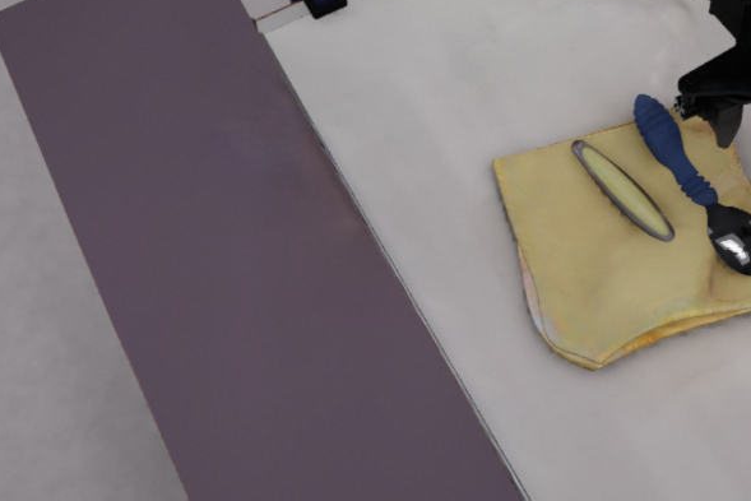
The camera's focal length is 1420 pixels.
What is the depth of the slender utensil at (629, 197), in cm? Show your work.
Actual size ~ 9.1 cm
Edges: (573, 141), (671, 239)
Apparent size = sqrt((671 - 573)**2 + (239 - 141)**2) = 139 px
Depth = focal length * actual size / apparent size = 1420 * 9.1 / 139 = 93.0 cm
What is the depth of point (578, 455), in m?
0.818
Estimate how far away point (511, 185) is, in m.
0.905
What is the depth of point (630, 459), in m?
0.813
